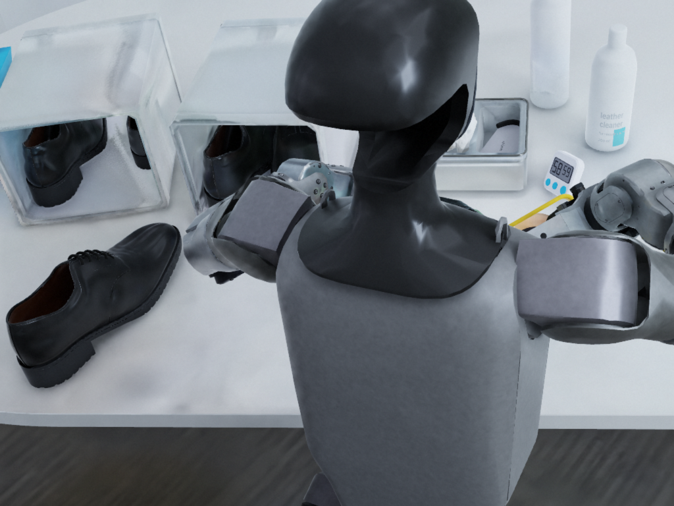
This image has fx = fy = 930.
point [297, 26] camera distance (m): 1.42
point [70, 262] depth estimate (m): 1.18
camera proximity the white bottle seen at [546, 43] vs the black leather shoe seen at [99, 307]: black leather shoe
